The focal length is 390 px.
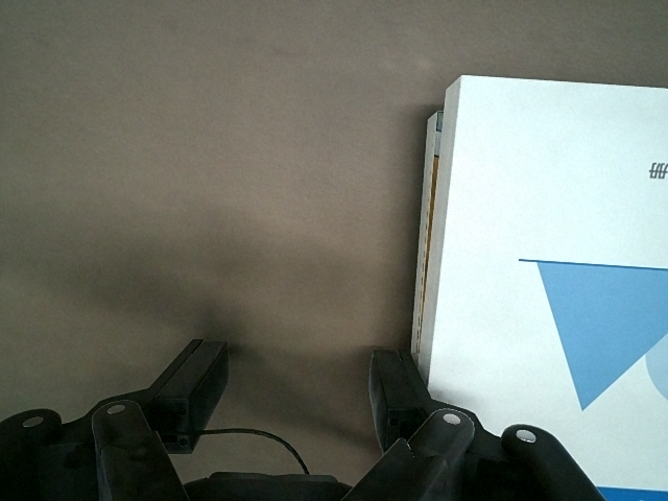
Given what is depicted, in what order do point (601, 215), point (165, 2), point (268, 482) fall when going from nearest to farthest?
1. point (268, 482)
2. point (601, 215)
3. point (165, 2)

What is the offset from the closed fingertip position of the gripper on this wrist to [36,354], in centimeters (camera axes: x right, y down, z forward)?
(-12.2, -0.1, 0.0)

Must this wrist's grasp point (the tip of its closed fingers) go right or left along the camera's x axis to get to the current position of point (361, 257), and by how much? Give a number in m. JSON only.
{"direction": "right", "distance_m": 0.027}

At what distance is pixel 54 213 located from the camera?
16.7 cm

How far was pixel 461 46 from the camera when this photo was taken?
0.155m

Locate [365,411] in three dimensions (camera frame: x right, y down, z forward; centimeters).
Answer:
(1.5, 7.5, 17.9)

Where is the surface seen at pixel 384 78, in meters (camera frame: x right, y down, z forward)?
(0.021, -0.070, 0.157)

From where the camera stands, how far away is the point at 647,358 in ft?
0.451

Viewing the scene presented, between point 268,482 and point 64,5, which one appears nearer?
point 268,482

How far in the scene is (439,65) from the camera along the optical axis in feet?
0.511

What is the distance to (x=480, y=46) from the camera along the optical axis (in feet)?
0.507

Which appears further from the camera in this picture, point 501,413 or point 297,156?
point 297,156

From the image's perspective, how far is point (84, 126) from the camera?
161 mm

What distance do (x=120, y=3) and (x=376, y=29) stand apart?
0.103 metres

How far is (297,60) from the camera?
0.513 ft

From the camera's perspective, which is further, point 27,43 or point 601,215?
point 27,43

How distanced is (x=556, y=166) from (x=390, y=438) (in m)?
0.104

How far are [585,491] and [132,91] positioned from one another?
0.196 meters

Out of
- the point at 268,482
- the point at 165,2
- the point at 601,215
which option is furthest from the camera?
the point at 165,2

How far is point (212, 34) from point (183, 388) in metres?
0.135

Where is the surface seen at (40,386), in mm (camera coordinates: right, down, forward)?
(-137, 63, 179)

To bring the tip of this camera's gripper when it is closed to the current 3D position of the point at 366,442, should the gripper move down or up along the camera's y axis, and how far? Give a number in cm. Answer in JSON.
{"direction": "down", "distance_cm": 4.1}

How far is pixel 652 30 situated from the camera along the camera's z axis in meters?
0.153

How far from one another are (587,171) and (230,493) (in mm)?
140

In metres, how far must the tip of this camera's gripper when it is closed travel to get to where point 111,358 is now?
0.088

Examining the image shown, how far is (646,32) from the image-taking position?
0.153m

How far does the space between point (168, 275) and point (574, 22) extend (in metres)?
0.197
